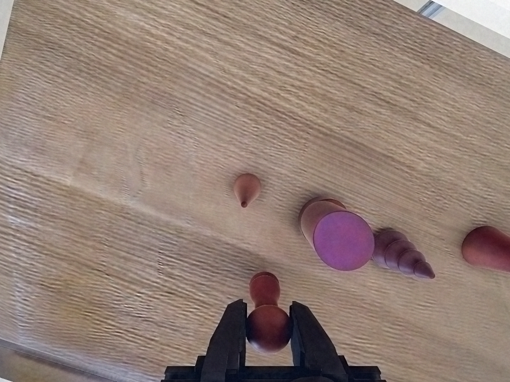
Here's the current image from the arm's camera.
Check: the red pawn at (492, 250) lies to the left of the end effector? no
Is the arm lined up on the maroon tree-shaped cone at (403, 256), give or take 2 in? no
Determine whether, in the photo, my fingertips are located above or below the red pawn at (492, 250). below
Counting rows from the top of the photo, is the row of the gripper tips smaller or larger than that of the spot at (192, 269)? larger
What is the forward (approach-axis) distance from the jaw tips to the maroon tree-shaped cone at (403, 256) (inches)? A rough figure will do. 1 in
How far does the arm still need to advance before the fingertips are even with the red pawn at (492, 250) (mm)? 41 mm
